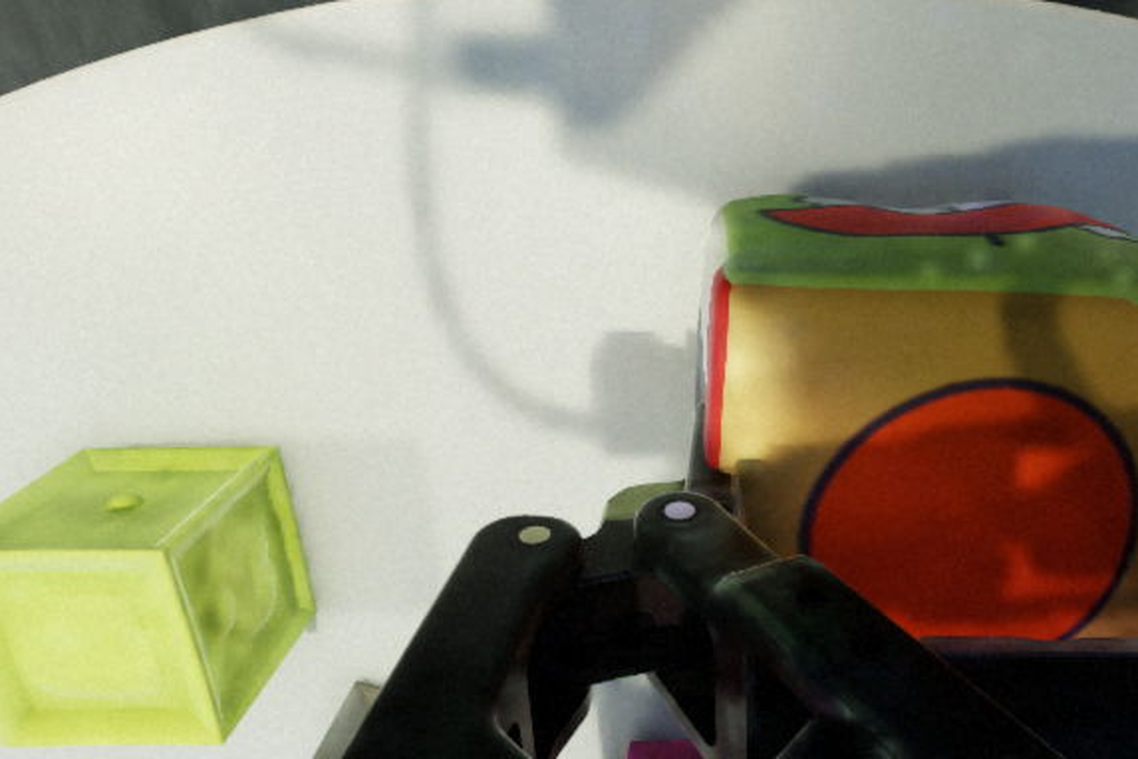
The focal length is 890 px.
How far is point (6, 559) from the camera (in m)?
0.190
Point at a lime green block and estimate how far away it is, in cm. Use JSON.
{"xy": [102, 626], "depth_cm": 19.9}
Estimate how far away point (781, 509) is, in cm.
13.2
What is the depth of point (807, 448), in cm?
12.7
